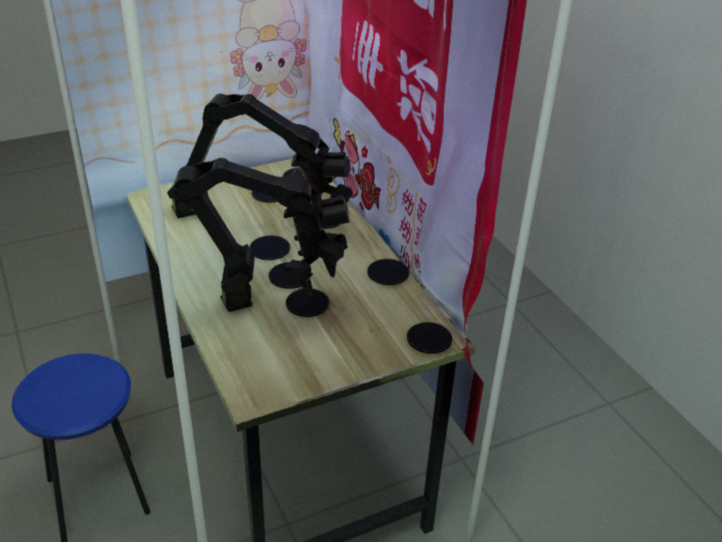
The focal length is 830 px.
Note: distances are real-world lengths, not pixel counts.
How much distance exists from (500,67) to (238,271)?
0.79 m

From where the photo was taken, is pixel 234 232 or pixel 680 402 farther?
pixel 680 402

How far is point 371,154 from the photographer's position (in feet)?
7.58

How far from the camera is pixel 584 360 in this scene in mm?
3055

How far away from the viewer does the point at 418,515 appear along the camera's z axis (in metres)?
2.49

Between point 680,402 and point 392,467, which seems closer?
point 392,467

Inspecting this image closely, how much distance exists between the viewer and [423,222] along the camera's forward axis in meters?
2.04

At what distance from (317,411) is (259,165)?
0.85 meters

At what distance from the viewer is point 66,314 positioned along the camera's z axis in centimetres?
317.0

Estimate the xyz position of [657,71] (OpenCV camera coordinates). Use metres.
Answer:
(0.921, -0.621, 2.573)

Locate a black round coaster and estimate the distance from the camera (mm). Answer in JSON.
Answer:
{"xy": [273, 247], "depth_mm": 2284}

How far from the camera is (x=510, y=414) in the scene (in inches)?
111.37

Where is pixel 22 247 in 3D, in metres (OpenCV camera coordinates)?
(-1.434, -0.097, 3.504)

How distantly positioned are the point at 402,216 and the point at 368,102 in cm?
32.0

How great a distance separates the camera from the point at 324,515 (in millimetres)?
2478

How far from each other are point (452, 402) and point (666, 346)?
3.323ft

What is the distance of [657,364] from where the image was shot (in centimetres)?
290.3
